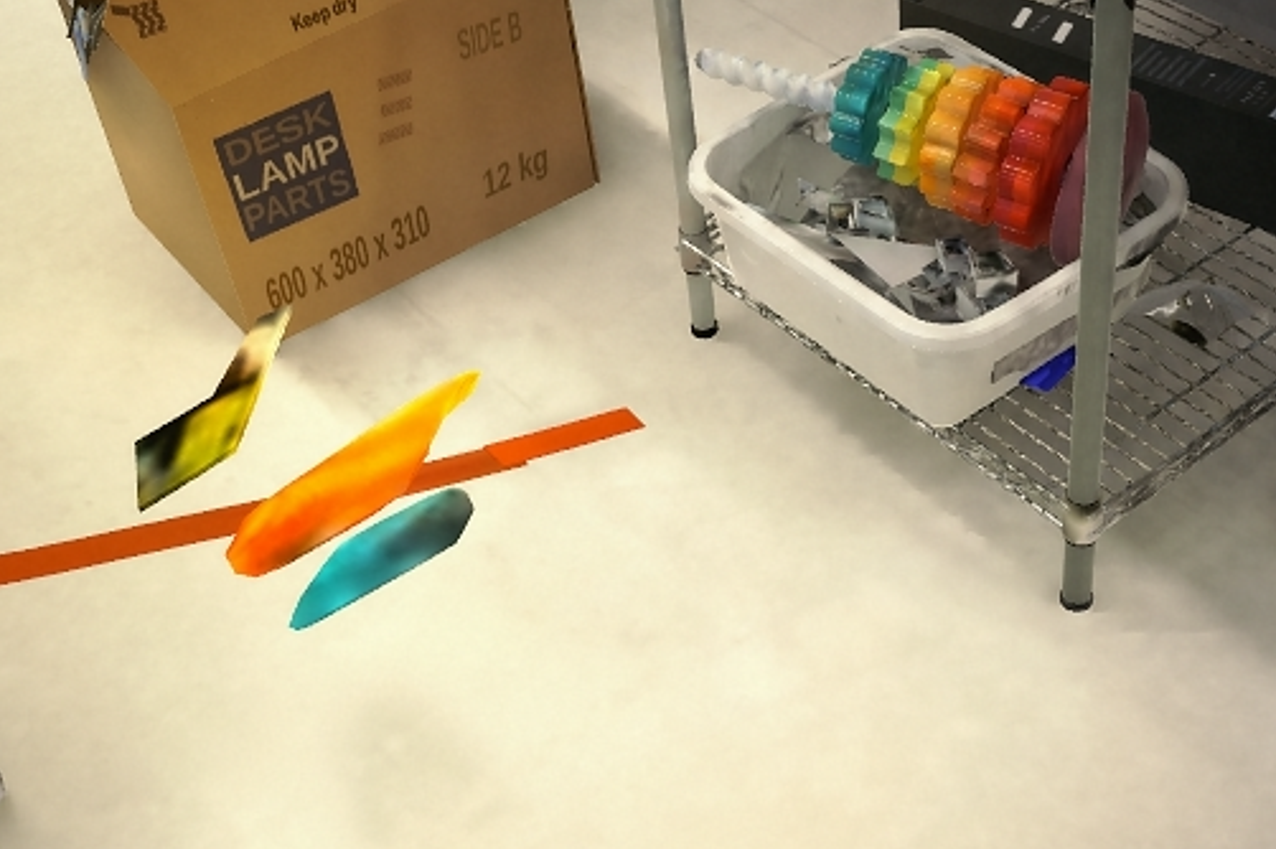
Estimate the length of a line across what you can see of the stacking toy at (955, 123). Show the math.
Real size: about 12.1 cm
Opposite edges: (927, 197), (978, 66)
Size in the image = sqrt((978 - 927)^2 + (197 - 66)^2) = 141 px
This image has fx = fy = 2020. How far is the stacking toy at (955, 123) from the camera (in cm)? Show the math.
Distance = focal length * real size / size in the image = 2020 * 12.1 / 141 = 173.3 cm
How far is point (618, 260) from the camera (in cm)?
218.3
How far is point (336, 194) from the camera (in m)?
2.109
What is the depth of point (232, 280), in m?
2.105
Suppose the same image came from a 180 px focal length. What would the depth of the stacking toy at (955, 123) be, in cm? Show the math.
Distance = focal length * real size / size in the image = 180 * 12.1 / 141 = 15.4 cm
